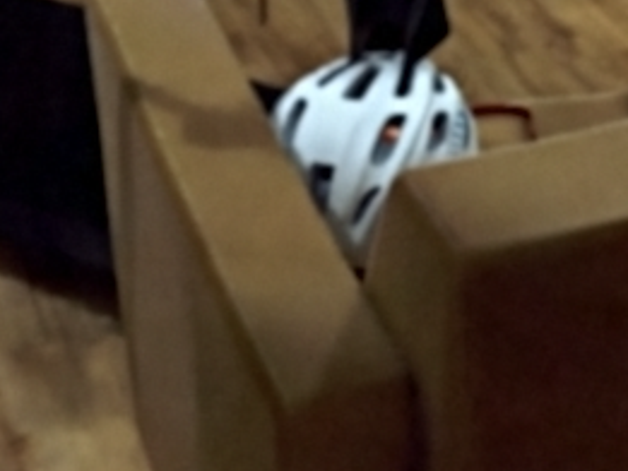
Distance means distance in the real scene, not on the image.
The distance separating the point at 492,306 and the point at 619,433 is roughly 0.18 m.
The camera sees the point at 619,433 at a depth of 1.27 m.
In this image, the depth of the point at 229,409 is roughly 1.39 m.
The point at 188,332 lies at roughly 1.52 m from the camera.
